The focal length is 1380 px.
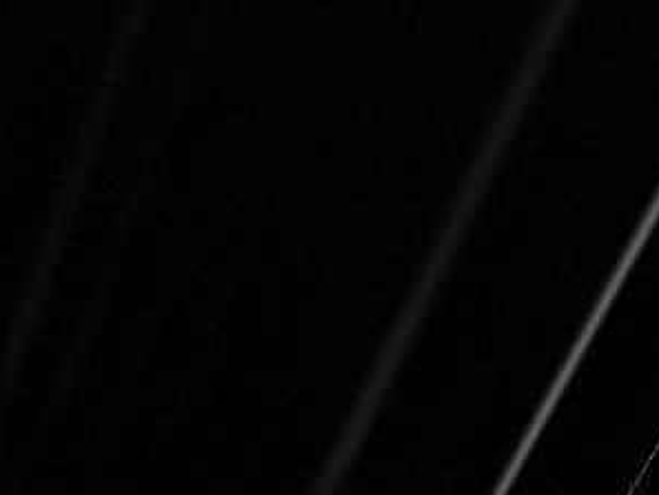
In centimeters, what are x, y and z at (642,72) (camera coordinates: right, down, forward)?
(29.1, -16.3, 130.4)

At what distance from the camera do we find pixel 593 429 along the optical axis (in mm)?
1469

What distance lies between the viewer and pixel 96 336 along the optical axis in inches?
56.64

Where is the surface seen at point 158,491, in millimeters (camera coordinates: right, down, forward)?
(-190, 272, 1521)

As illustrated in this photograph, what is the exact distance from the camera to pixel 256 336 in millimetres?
1440

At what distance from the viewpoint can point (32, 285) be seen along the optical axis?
141.5 cm

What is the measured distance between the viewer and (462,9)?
128.5cm

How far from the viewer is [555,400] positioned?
57.75 inches

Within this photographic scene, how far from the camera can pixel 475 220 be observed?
1.406m

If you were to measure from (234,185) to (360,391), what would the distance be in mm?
256

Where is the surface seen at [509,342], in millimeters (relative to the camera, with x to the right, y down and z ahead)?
(181, 96, 1395)

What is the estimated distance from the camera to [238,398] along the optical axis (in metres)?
1.463

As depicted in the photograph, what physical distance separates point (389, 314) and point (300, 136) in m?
0.198

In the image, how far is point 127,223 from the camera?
1377mm

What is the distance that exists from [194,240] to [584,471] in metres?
0.484
